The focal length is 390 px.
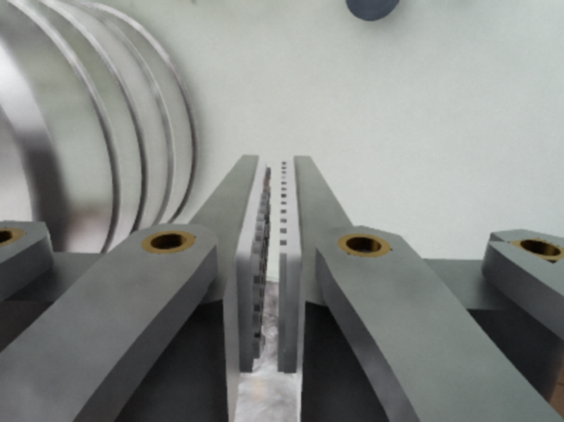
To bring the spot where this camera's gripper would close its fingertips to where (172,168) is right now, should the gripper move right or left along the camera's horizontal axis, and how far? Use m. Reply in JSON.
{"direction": "left", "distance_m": 0.059}

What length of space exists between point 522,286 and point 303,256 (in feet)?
0.081

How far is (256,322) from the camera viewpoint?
0.197ft

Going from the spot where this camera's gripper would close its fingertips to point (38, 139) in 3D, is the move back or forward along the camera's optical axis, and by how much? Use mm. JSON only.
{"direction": "forward", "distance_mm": 42}

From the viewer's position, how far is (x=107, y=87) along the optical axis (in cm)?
17.9

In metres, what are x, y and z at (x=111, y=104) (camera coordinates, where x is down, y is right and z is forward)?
(-0.049, -0.078, 0.178)

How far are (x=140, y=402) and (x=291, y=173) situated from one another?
0.058 metres

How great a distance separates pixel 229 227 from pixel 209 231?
12 millimetres

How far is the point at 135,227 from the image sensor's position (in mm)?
211

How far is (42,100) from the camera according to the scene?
0.149 meters

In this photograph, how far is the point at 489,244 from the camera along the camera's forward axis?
0.046m

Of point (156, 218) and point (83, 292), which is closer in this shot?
point (83, 292)

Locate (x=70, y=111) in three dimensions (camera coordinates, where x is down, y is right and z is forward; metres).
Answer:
(-0.040, -0.086, 0.159)

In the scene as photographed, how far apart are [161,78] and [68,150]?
0.258 ft

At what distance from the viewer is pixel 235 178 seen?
84 mm

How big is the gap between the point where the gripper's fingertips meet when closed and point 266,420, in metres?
0.332

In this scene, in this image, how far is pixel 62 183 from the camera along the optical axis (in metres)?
0.156

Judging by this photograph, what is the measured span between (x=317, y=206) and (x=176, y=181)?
6.89 inches

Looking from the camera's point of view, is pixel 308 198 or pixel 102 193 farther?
pixel 102 193

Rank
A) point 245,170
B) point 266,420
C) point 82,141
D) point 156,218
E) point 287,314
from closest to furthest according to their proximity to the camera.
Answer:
point 287,314, point 245,170, point 82,141, point 156,218, point 266,420

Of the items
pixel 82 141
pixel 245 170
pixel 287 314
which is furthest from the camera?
pixel 82 141

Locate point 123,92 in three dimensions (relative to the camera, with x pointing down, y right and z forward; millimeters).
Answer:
(-56, -75, 185)

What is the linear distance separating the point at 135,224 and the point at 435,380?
20.4 centimetres

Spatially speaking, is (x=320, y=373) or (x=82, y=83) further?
(x=82, y=83)

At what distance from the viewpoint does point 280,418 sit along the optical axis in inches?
15.05

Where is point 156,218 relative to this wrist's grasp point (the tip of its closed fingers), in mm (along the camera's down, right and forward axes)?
(7, -72, 125)

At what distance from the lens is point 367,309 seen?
3.4 cm
